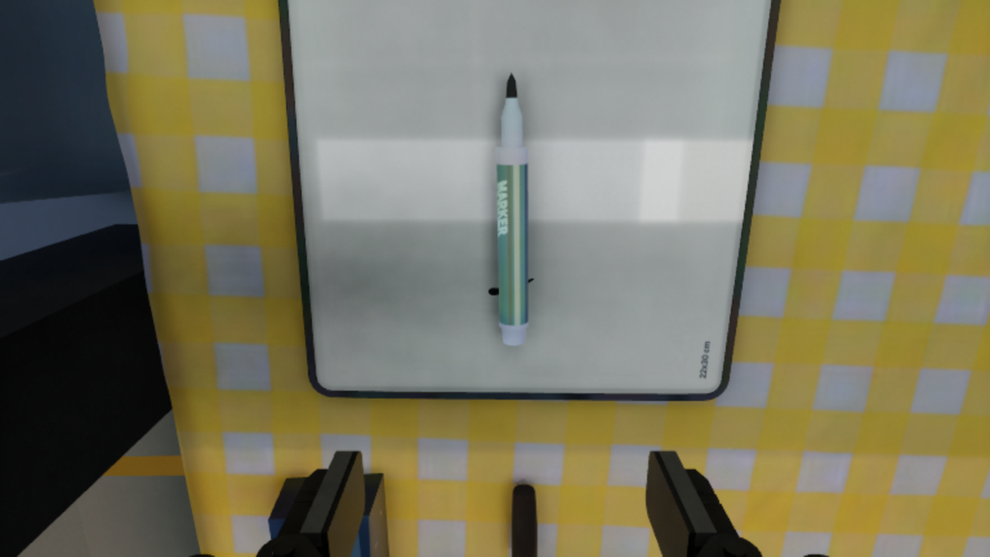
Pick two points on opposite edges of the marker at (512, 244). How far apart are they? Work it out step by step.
Physical size ≈ 13.2 cm
Endpoints: (512, 73), (512, 345)
Apparent size = 345 - 73 = 272 px
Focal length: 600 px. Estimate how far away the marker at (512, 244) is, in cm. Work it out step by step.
Depth = focal length · physical size / apparent size = 600 · 13.2 / 272 = 29.1 cm
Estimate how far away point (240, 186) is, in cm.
30.1
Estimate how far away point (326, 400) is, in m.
0.335
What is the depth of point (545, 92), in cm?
28.5
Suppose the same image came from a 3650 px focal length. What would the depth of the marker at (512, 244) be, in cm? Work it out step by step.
Depth = focal length · physical size / apparent size = 3650 · 13.2 / 272 = 177.1 cm
